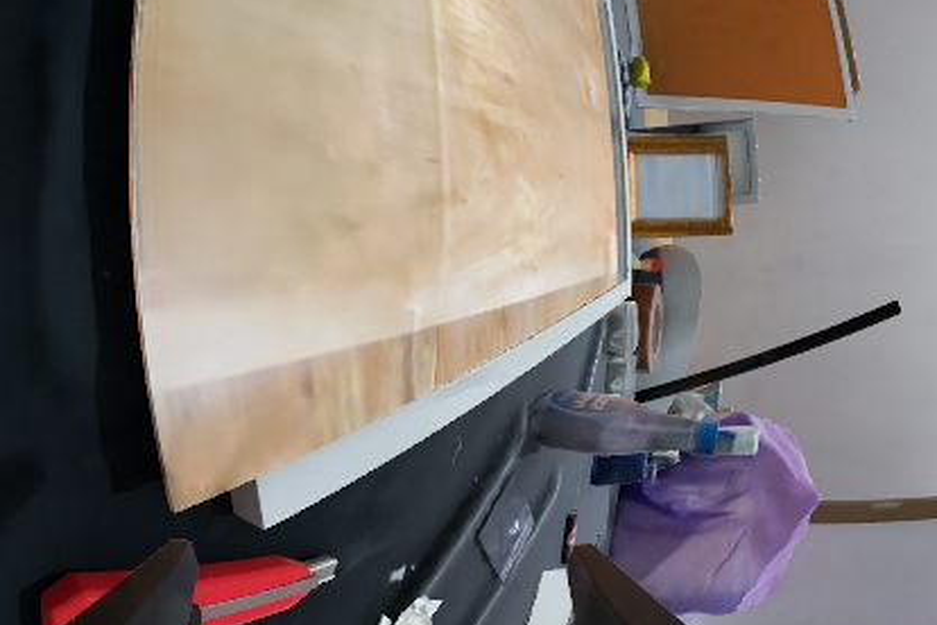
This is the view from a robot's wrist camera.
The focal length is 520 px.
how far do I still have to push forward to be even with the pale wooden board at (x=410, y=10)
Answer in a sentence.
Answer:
For the fingertips to be even with the pale wooden board at (x=410, y=10), the arm must advance 7.7 inches.
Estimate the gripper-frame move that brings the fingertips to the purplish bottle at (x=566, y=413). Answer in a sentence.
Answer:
The fingertips will meet the purplish bottle at (x=566, y=413) after a gripper-frame move of 5.8 inches to the right, 5.7 inches down and 11.0 inches forward.
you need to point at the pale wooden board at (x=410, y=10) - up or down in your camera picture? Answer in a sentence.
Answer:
Pointing the TCP at the pale wooden board at (x=410, y=10) means moving it in the image up.
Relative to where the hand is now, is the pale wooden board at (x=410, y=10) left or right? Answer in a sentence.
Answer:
Horizontally, the pale wooden board at (x=410, y=10) is offset from the gripper to the right.
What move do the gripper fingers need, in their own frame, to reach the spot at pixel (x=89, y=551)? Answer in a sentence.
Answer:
Getting the fingertips onto the spot at pixel (x=89, y=551) requires moving 4.0 inches to the left, 1.6 inches down and 1.0 inches forward.
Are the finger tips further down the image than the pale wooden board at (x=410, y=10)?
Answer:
Yes.
